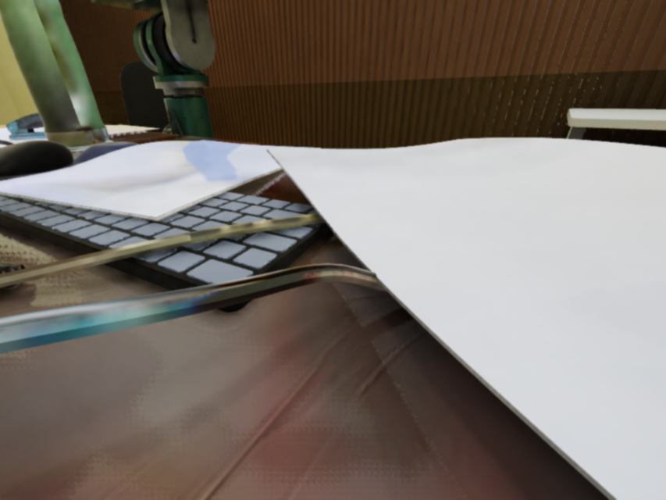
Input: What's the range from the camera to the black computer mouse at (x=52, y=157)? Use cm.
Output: Looks like 30.8 centimeters.
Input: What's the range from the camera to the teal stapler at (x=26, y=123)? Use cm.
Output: Looks like 54.5 centimeters.
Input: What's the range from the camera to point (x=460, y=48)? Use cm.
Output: Looks like 112.5 centimeters.
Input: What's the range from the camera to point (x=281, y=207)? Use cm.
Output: Looks like 20.2 centimeters.
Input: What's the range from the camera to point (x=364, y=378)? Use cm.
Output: Looks like 9.2 centimeters.
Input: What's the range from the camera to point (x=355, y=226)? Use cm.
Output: Looks like 14.9 centimeters.
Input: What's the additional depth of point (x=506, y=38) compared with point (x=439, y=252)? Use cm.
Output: By about 93.8 centimeters.
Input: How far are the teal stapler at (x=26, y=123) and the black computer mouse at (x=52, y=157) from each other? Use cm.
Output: The distance is about 40.9 centimeters.
